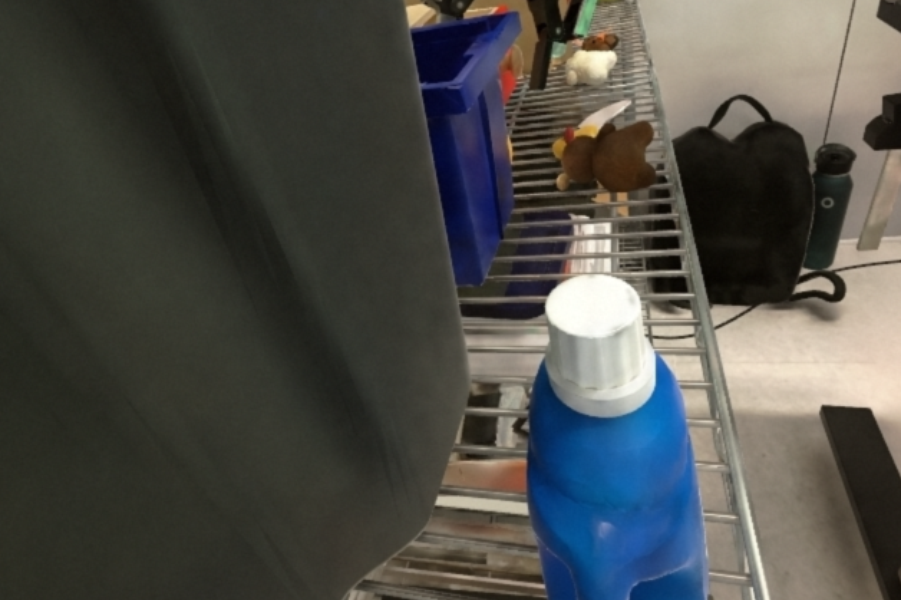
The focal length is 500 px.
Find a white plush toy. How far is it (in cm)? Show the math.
Position in the image: (598, 66)
Edges: (565, 68), (612, 68)
Size in the image = 612 - 565 = 47 px
Actual size ≈ 5.3 cm
Depth = focal length × actual size / size in the image = 500 × 5.3 / 47 = 56.4 cm
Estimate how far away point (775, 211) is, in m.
1.098
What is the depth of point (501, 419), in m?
0.660
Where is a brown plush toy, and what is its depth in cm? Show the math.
Position in the image: (624, 155)
Edges: (561, 159), (645, 156)
Size in the image = √((645 - 561)² + (159 - 156)²) = 84 px
Actual size ≈ 6.1 cm
Depth = focal length × actual size / size in the image = 500 × 6.1 / 84 = 36.3 cm
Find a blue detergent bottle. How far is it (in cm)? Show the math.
Position in the image: (634, 516)
Edges: (529, 519), (701, 503)
Size in the image = √((701 - 529)² + (519 - 503)²) = 173 px
Actual size ≈ 4.0 cm
Depth = focal length × actual size / size in the image = 500 × 4.0 / 173 = 11.6 cm
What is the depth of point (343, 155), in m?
0.125
